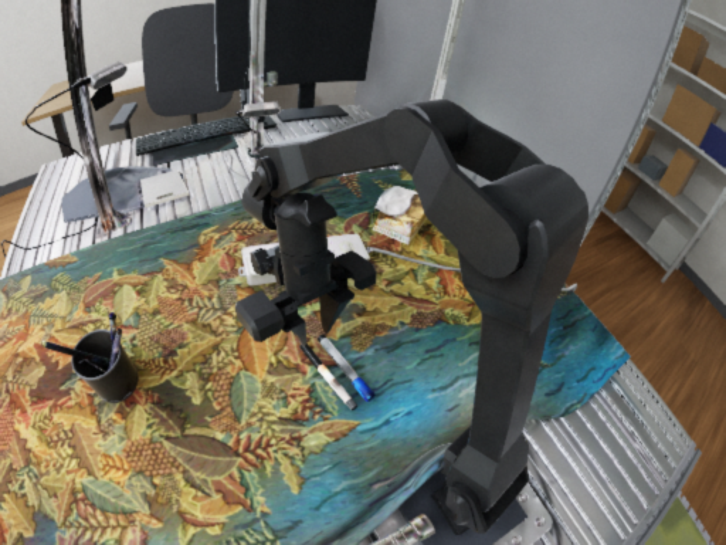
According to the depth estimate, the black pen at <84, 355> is 0.410 m from the camera.
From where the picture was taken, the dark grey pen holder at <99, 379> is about 0.393 m away.
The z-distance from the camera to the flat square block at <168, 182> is 0.817 m.
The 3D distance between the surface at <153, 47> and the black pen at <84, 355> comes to 1.605 m.
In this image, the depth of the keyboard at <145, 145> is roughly 0.936 m.
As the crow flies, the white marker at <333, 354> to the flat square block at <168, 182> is 0.623 m.
